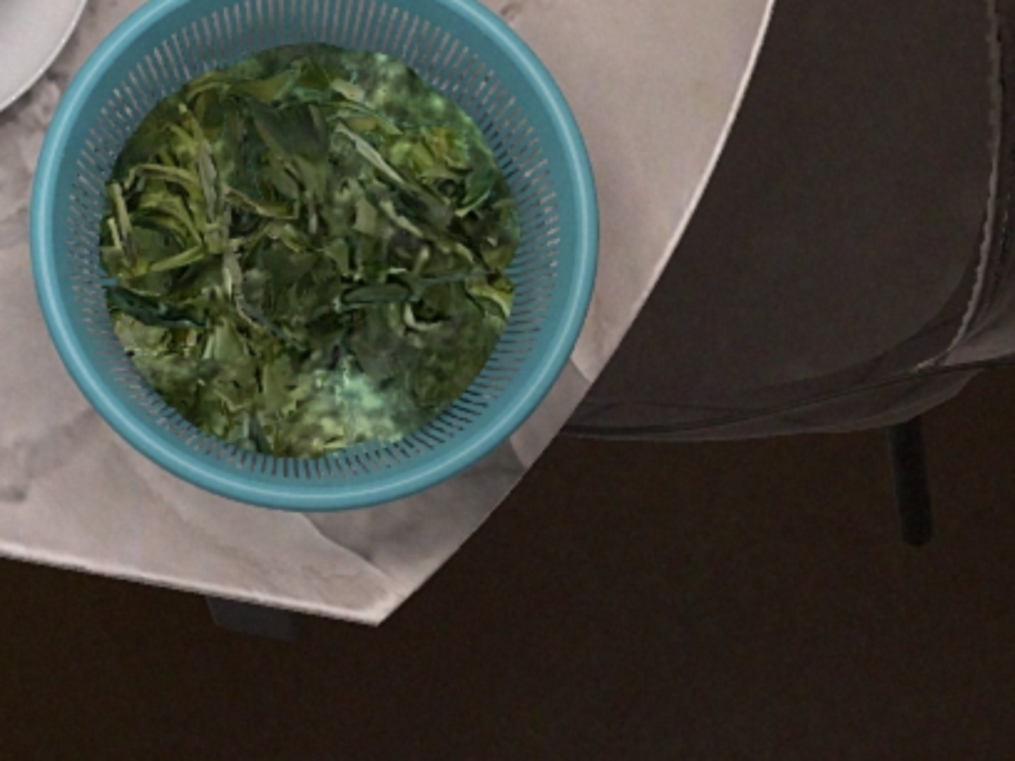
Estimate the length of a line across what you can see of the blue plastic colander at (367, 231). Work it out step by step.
Real size: about 26.6 cm
Edges: (29, 231), (599, 231)
Apparent size = 599 - 29 = 570 px
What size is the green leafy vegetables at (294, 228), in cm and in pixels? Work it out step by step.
Real size: about 20.0 cm
Edges: (194, 78), (425, 424)
Apparent size = sqrt((425 - 194)^2 + (424 - 78)^2) = 416 px
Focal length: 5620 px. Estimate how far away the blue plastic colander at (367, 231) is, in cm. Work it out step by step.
Distance = focal length * real size / apparent size = 5620 * 26.6 / 570 = 262.3 cm
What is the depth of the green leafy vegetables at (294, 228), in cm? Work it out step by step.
Distance = focal length * real size / apparent size = 5620 * 20.0 / 416 = 270.2 cm
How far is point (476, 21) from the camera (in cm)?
264.0
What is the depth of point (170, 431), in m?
2.64
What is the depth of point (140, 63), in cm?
266.4
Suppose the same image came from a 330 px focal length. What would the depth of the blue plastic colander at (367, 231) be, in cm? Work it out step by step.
Distance = focal length * real size / apparent size = 330 * 26.6 / 570 = 15.4 cm
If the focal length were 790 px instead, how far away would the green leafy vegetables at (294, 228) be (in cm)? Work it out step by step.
Distance = focal length * real size / apparent size = 790 * 20.0 / 416 = 38.0 cm
